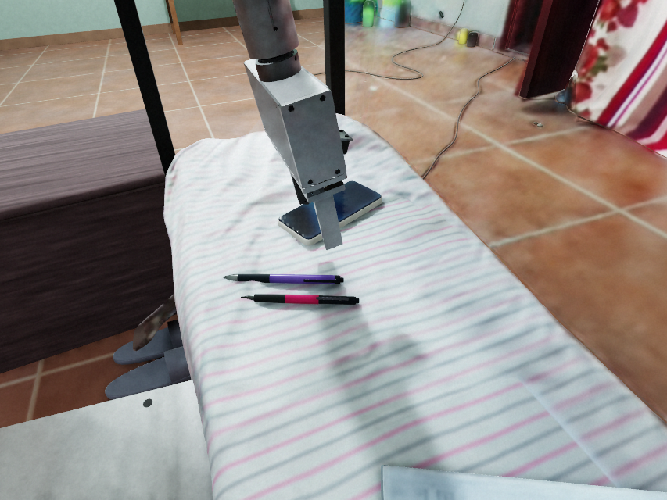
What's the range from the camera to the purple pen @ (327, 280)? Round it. 49 centimetres
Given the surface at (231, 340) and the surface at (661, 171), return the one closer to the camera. the surface at (231, 340)
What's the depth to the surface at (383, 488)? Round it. 31 centimetres
